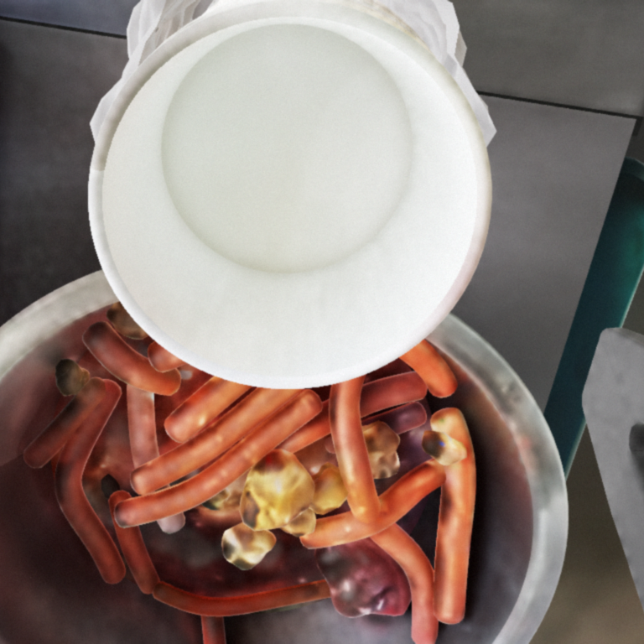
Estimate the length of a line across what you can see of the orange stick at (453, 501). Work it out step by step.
Real size ≈ 13.9 cm
Opposite edges: (452, 407), (455, 623)
Size in the image = √((455 - 452)² + (623 - 407)²) = 216 px
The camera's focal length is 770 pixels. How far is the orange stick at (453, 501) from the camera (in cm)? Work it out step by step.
Distance = focal length × real size / size in the image = 770 × 13.9 / 216 = 49.6 cm
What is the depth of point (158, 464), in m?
0.447
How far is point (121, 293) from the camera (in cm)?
17.8
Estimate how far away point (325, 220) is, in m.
0.223
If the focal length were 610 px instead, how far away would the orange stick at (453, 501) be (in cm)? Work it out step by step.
Distance = focal length × real size / size in the image = 610 × 13.9 / 216 = 39.3 cm
